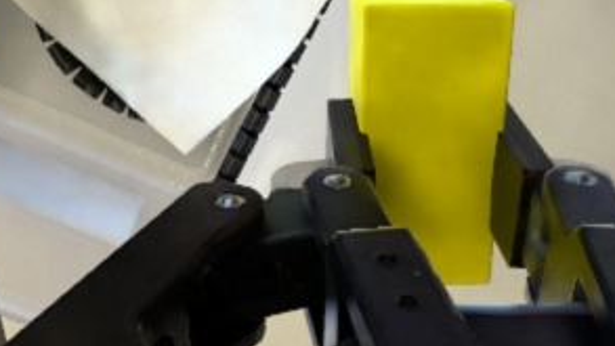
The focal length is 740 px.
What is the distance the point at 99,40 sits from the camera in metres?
0.33

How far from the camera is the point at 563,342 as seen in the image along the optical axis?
0.10 m

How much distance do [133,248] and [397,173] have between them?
0.06 metres

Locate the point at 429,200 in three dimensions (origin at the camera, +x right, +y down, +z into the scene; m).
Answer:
(0.025, 0.006, 0.154)

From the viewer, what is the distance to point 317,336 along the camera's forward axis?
0.12 m

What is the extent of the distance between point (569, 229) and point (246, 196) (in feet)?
0.17

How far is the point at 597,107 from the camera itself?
0.37 meters

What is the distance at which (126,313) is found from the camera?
0.10 metres

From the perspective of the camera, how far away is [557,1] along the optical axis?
354mm

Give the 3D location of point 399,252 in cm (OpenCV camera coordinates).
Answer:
(1.2, 1.1, 9.9)

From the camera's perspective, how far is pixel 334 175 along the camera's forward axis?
12.6cm

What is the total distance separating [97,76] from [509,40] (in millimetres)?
241

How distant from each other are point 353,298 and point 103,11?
0.27 meters

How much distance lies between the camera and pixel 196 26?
0.34m

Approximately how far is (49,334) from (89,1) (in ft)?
0.85

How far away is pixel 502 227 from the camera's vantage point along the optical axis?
0.485 feet

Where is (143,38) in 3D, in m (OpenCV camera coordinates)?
(-0.075, -0.061, 0.337)
